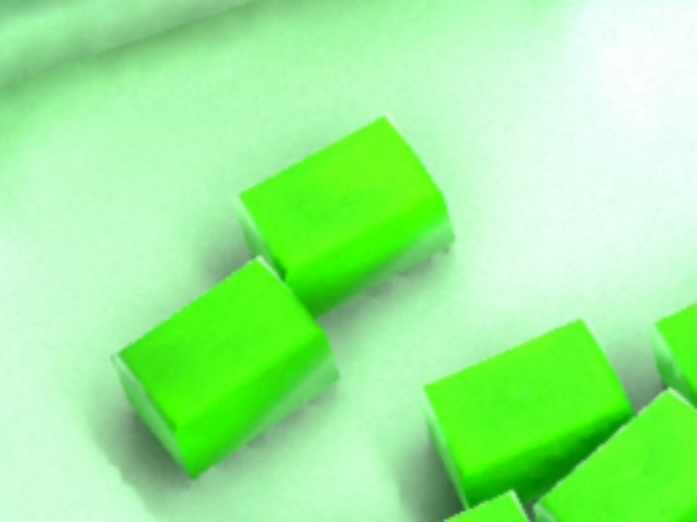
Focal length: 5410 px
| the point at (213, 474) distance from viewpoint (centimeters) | 42 |
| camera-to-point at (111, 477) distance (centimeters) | 42 |
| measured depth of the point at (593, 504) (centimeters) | 40 |
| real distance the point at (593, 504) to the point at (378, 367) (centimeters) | 3 |
